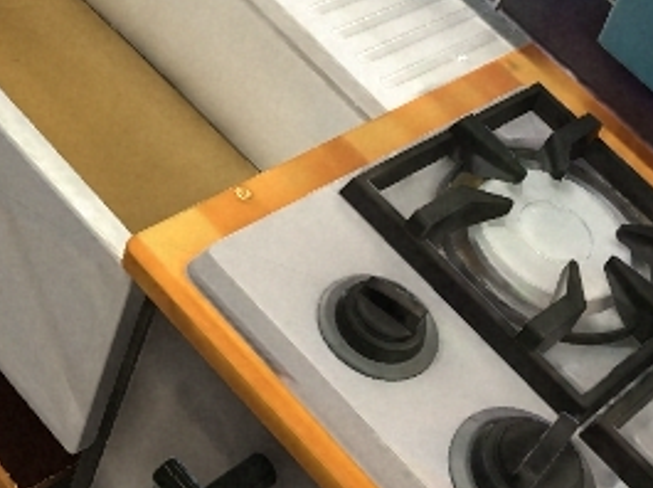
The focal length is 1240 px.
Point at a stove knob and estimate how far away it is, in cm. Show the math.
Position in the image: (518, 467)
Endpoints: (473, 477), (583, 468)
Apparent size = sqrt((583 - 473)^2 + (477 - 468)^2) = 110 px
Real size ≈ 4.1 cm
Depth = focal length * real size / apparent size = 1240 * 4.1 / 110 = 46.2 cm
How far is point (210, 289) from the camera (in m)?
0.481
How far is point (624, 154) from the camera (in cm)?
63.3
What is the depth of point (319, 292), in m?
0.486
